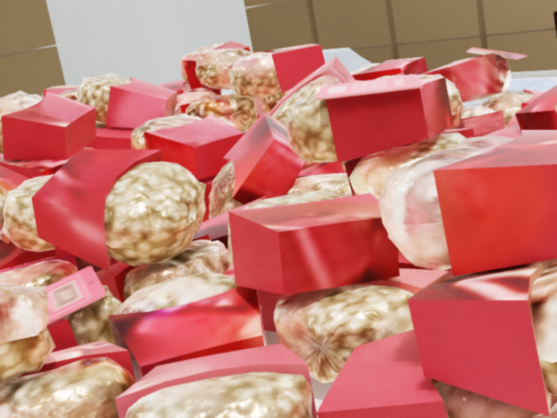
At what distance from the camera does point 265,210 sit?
0.43m

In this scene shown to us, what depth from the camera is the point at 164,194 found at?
49.7 centimetres

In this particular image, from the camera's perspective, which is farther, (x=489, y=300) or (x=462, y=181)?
(x=462, y=181)

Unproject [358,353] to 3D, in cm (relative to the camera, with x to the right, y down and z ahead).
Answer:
(3.3, 5.9, 36.5)

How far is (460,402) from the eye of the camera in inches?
11.78

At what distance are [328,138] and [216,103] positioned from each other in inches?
15.06

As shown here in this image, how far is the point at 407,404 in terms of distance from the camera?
0.994 ft

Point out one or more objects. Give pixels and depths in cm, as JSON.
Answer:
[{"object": "red box", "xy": [339, 91], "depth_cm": 48.4}, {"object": "loose ornament", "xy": [426, 203], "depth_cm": 30.4}]

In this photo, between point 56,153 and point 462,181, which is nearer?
point 462,181

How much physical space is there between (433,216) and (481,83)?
54.0 cm

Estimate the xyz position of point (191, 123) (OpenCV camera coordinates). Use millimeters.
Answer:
(-73, -72, 749)

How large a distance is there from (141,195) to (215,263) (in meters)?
0.06

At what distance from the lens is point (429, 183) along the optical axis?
304mm

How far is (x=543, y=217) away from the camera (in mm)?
285

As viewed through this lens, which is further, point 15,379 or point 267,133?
point 267,133

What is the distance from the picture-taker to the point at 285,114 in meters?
0.74

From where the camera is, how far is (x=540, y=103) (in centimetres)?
62.5

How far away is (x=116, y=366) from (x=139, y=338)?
38mm
